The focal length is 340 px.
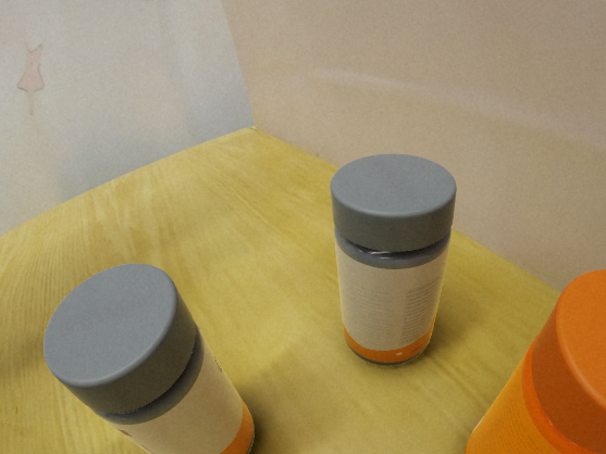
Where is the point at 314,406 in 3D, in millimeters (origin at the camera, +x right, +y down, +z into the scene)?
(6, 90, 155)

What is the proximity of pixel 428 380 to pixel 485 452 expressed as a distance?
65mm

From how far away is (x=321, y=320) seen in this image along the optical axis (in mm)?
201

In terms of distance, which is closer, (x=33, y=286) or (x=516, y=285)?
(x=516, y=285)

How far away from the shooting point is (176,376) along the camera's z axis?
0.09 metres

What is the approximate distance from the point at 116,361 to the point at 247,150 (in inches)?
15.18

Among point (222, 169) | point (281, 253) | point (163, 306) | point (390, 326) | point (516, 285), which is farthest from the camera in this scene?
point (222, 169)

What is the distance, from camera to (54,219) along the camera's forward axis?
36.7 cm

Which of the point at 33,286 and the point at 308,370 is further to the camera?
the point at 33,286

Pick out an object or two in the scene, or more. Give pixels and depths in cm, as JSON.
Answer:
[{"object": "grey jar lid", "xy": [113, 326], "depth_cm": 8.7}, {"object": "vitamin jar lid", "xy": [391, 200], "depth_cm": 11.8}]

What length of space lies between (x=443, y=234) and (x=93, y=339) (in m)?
0.12

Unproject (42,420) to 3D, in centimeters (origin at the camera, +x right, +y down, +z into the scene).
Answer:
(-16.5, 12.2, 14.9)

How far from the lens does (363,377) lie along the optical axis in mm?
165

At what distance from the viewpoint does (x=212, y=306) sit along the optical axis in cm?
22.1

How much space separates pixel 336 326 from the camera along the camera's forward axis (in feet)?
0.64

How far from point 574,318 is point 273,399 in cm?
14.4

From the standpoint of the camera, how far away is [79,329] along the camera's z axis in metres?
0.09

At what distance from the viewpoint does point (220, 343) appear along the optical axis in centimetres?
19.5
